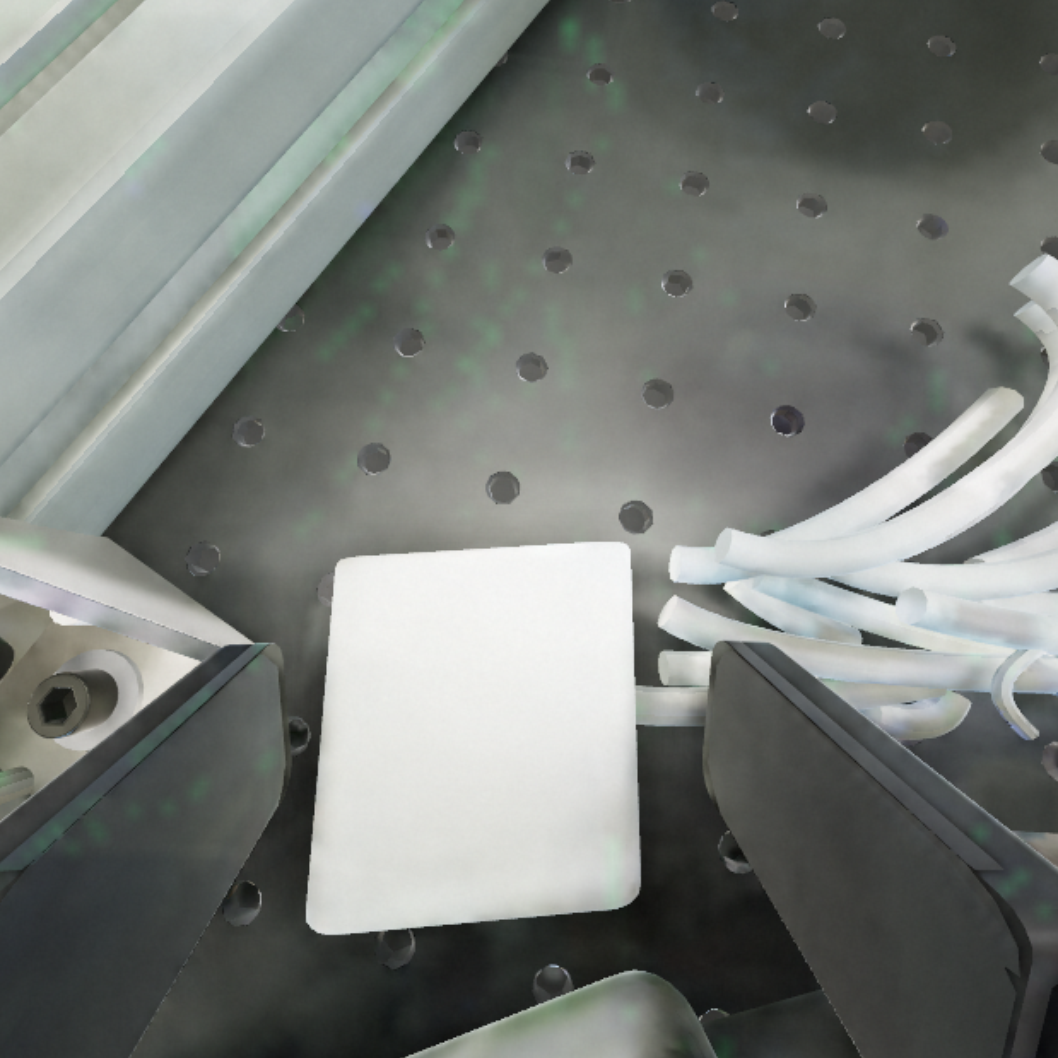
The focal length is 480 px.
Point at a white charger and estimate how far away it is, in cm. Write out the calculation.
Location: (530, 739)
Opposite edges: (321, 742), (635, 732)
Apparent size = √((635 - 321)² + (742 - 732)²) = 314 px
Physical size ≈ 4.0 cm
Distance from the camera = focal length × physical size / apparent size = 480 × 4.0 / 314 = 6.1 cm
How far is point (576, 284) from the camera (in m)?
0.100
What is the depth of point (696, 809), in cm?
7.9
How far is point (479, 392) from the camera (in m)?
0.095
